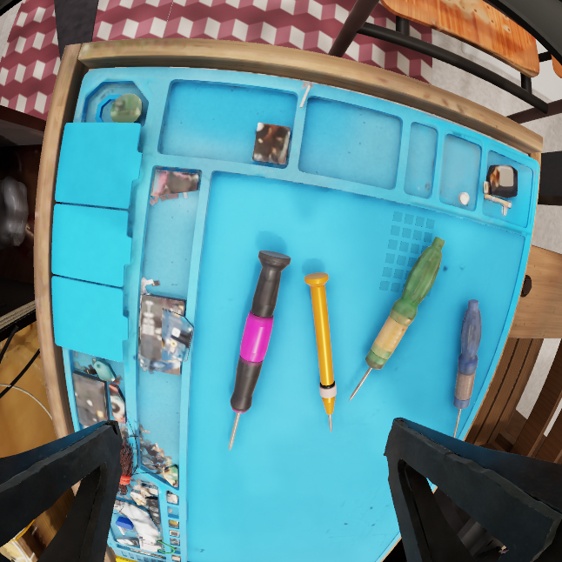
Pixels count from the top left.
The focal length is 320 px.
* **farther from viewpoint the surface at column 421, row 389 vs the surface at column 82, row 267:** The surface at column 421, row 389
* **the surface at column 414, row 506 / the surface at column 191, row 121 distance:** 19.2 cm
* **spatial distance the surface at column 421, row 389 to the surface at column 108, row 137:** 25.4 cm
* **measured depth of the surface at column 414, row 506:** 6.8 cm
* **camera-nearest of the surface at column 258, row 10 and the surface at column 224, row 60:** The surface at column 224, row 60
